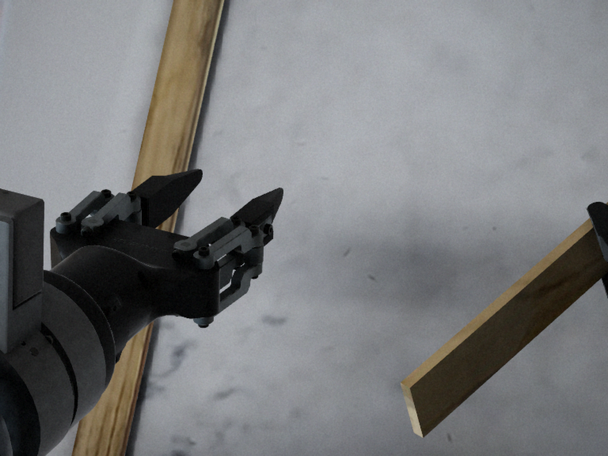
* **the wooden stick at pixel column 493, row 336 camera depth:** 0.77 m
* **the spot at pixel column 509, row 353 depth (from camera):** 0.78 m
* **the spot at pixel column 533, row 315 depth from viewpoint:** 0.78 m
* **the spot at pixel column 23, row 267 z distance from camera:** 0.73 m
